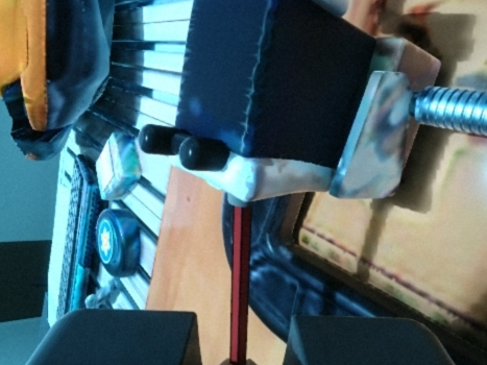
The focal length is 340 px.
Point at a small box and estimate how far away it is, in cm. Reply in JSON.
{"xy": [113, 178], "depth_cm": 36.5}
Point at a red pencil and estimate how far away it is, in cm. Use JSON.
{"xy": [237, 323], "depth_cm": 12.7}
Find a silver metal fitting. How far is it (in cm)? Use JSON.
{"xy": [104, 291], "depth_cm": 40.1}
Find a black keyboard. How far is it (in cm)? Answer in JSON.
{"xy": [80, 259], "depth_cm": 44.9}
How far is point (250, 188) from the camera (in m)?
0.093
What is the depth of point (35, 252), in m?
1.508
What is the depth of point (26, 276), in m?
1.497
